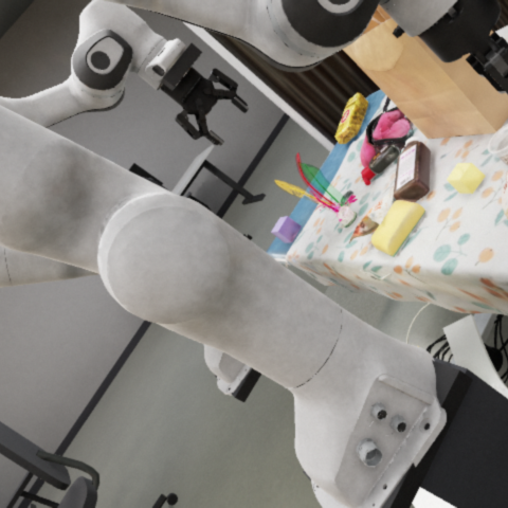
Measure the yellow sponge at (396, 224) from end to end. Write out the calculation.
Physical span ≈ 10.0 cm
Edges: (380, 250), (412, 202)
Apparent span = √((412 − 380)² + (250 − 202)²) = 58 px
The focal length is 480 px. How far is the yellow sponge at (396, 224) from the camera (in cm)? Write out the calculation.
Distance = focal length × physical span ÷ apparent span = 480 × 10.0 ÷ 58 = 82.8 cm
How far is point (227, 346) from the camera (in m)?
0.462
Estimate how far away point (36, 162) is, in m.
0.382
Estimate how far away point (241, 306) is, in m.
0.428
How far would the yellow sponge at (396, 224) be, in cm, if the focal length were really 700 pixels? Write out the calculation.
Distance = focal length × physical span ÷ apparent span = 700 × 10.0 ÷ 58 = 120.7 cm
